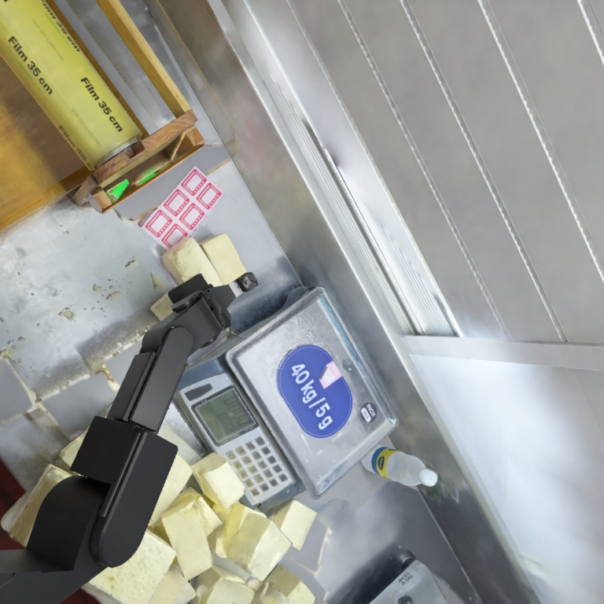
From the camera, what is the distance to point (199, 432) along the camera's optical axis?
3.732 ft

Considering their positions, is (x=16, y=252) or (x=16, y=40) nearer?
(x=16, y=40)

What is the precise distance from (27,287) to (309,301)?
0.507 metres

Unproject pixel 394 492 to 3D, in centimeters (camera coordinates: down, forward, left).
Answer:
(44.2, 137.7, -21.4)

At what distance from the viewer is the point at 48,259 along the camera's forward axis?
3.431ft

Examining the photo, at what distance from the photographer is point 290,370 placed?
1134 mm

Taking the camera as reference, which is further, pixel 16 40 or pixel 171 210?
pixel 171 210

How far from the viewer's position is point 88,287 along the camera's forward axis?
1.076 metres

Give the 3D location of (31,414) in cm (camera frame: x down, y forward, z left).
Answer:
(19.3, 102.7, 46.8)

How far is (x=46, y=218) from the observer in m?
1.046

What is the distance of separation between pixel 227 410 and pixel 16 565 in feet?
1.638

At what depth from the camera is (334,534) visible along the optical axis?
1.301 m

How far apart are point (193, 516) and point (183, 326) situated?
1.216ft

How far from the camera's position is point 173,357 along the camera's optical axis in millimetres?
835

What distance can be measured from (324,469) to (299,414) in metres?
0.123

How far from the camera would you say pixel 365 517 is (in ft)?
4.392

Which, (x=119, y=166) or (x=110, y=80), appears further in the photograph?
(x=110, y=80)
